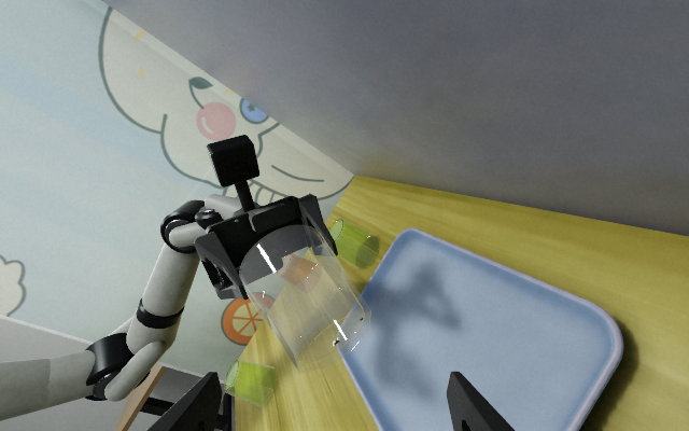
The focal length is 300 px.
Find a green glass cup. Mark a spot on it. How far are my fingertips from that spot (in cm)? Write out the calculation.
Where the fingertips would meet: at (334, 381), depth: about 11.7 cm
Green glass cup: at (245, 385), depth: about 54.9 cm
Forward = object depth - fingertip depth = 54.9 - 11.7 = 43.2 cm
Right of the fingertips: about -17.7 cm
Down from the fingertips: about 24.7 cm
Straight-line distance = sqrt(forward^2 + right^2 + down^2) = sqrt(43.2^2 + (-17.7)^2 + 24.7^2) = 52.8 cm
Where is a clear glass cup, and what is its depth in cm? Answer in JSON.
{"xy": [331, 322], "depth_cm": 19.2}
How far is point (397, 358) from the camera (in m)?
0.37
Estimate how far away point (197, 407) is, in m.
0.10
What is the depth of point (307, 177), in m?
0.78
